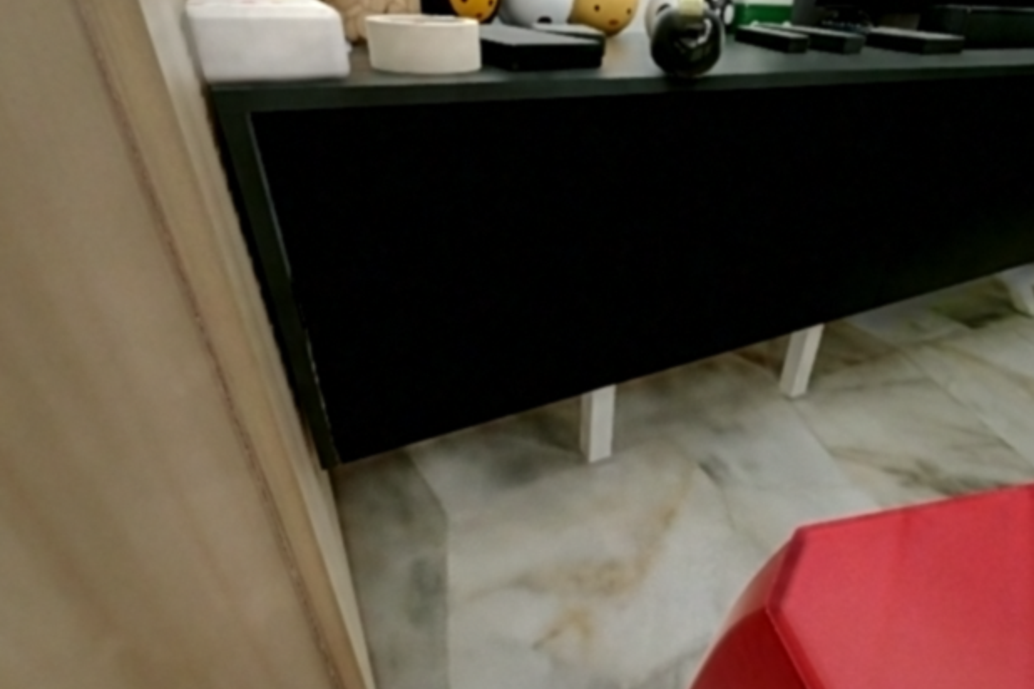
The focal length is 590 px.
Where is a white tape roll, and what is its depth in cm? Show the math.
Position in the image: (424, 42)
Opposite edges: (368, 44), (478, 44)
Span in pixels = 478 − 368 = 110 px
True span ≈ 8.9 cm
Distance from the camera = focal length × true span / span in pixels = 590 × 8.9 / 110 = 47.7 cm
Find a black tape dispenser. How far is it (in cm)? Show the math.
Position in the image: (675, 44)
Opposite edges: (659, 68), (713, 10)
Span in pixels = √((713 − 659)² + (68 − 10)²) = 79 px
True span ≈ 7.1 cm
Distance from the camera = focal length × true span / span in pixels = 590 × 7.1 / 79 = 53.0 cm
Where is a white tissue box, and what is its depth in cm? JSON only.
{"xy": [266, 42], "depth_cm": 40.5}
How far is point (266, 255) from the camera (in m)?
0.460
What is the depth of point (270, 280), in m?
0.470
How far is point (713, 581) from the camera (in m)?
0.758
